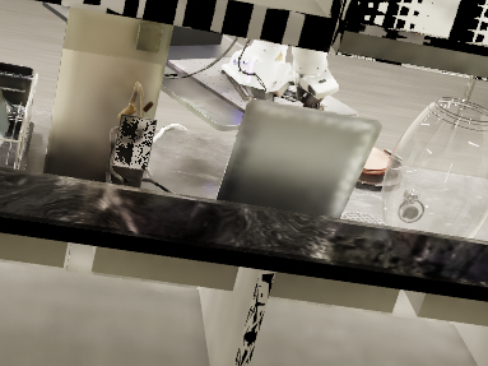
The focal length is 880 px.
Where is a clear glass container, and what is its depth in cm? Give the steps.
Location: (430, 172)
Edges: (433, 233), (454, 96)
Apparent size = √((454 − 433)² + (233 − 96)²) = 139 px
True size ≈ 31.3 cm
Depth = focal length × true size ÷ apparent size = 880 × 31.3 ÷ 139 = 198.2 cm
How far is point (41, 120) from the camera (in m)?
2.274
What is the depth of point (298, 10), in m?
1.683
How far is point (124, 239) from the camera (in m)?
1.830
